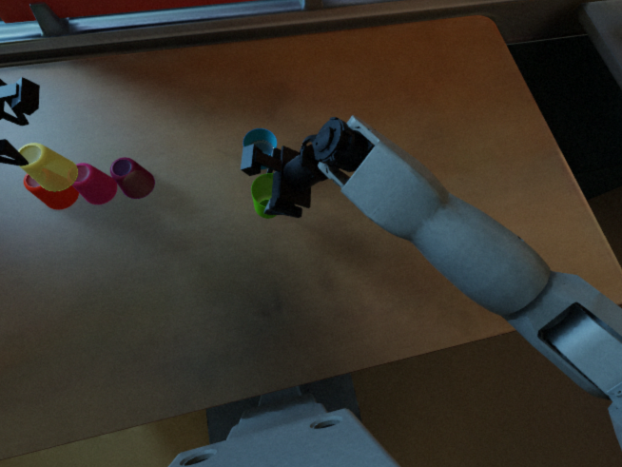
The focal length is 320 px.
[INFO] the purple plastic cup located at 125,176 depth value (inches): 26.7
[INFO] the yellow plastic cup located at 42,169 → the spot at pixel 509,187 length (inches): 41.5
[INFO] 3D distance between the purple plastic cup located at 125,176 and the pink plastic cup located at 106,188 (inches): 3.1
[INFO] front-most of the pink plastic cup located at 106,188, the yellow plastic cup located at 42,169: yellow plastic cup
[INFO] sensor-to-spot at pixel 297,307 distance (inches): 28.3
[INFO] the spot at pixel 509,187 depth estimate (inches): 33.6
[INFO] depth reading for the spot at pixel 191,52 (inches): 34.9
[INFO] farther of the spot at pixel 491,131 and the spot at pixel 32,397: spot at pixel 491,131
